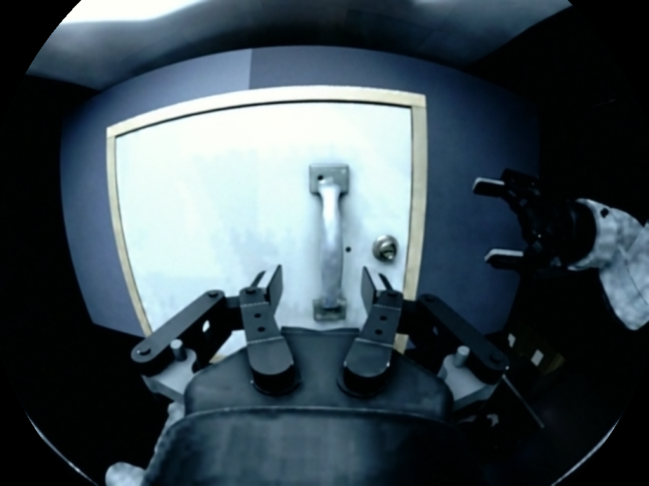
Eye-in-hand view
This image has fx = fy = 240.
Checking point (468, 113) against point (183, 407), the farther from the camera turns out to be point (183, 407).
The direct distance between point (183, 407) and point (591, 209) works out to 83.6 cm.
The distance between the camera and point (459, 169) comes out to 37.5 cm.
Seen from the camera, point (476, 105) lies at a depth of 33.9 cm.
The distance of point (459, 169) from point (177, 103) is about 52.9 cm.
The depth at point (591, 209) is 15.3 cm.
The z-distance from the camera to point (177, 103) is 31.5 cm.
The distance from the camera to point (432, 107) is 34.1 cm.
